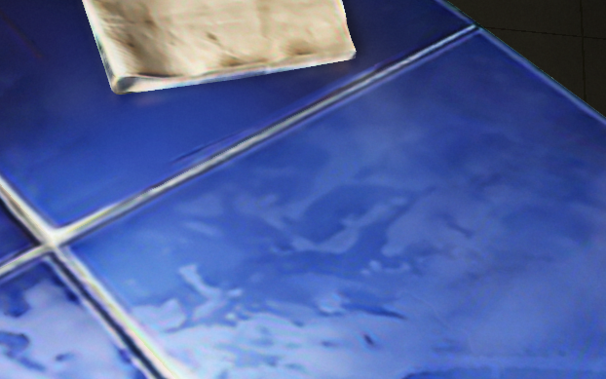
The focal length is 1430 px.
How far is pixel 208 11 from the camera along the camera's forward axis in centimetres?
84.9

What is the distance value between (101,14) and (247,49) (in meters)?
0.09

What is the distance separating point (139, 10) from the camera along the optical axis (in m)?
0.85

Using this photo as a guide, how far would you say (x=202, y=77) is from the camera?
0.81 meters

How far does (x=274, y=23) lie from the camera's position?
84.3 centimetres

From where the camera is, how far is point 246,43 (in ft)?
2.72

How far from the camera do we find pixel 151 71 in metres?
0.81

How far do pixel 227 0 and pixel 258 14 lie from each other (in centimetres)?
2.3

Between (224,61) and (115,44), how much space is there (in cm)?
6.3

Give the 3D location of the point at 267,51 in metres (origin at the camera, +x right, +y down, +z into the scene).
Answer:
(-0.021, -0.080, 0.825)

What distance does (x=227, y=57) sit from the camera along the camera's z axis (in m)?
0.82

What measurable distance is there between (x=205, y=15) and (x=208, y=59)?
41 millimetres

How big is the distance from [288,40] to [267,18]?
0.076 feet

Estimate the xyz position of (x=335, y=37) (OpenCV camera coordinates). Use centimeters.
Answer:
(1.9, -8.9, 83.5)

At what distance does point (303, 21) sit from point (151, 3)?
9.2cm

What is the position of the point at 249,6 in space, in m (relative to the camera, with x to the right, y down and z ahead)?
(-0.032, -0.109, 0.854)

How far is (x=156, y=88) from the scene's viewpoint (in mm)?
805

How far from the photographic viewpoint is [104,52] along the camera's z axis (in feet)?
2.67
